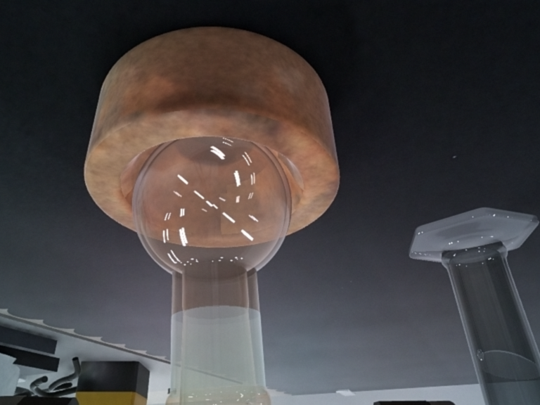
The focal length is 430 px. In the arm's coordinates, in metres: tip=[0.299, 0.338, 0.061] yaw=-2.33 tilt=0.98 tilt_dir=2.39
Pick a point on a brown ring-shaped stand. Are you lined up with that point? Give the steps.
Brown ring-shaped stand: pixel (221, 97)
Where the gripper would land if lowered straight down: (226, 240)
Gap right in the image ~ -0.001 m
Gap up in the image ~ 0.025 m
Image right, in the arm's axes = (cos(yaw), sin(yaw)) = (cos(-2.33), sin(-2.33)) = (-0.688, -0.725)
Image up, in the arm's axes = (-sin(yaw), cos(yaw)) = (0.725, -0.688)
Move = gap right * image right + gap up * image up = -0.001 * (-0.688, -0.725) + 0.025 * (0.725, -0.688) = (0.019, -0.016) m
Target = tip + move = (0.299, 0.338) + (0.019, -0.016) = (0.318, 0.322) m
Distance to move = sqrt(0.019**2 + (-0.016)**2) = 0.025 m
Lined up (within 0.02 m)? 0.025 >= 0.02, so no
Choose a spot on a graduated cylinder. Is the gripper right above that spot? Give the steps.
Graduated cylinder: pixel (479, 247)
Where the gripper would land if lowered straight down: (226, 240)
Gap right in the image ~ 0.121 m
Gap up in the image ~ -0.088 m
Image right, in the arm's axes = (cos(yaw), sin(yaw)) = (cos(-2.33), sin(-2.33)) = (-0.688, -0.725)
Image up, in the arm's axes = (-sin(yaw), cos(yaw)) = (0.725, -0.688)
Move = gap right * image right + gap up * image up = 0.121 * (-0.688, -0.725) + (-0.088) * (0.725, -0.688) = (-0.147, -0.027) m
Target = tip + move = (0.299, 0.338) + (-0.147, -0.027) = (0.152, 0.311) m
Distance to move = sqrt((-0.147)**2 + (-0.027)**2) = 0.149 m
Lined up (within 0.02 m)? 0.149 >= 0.02, so no
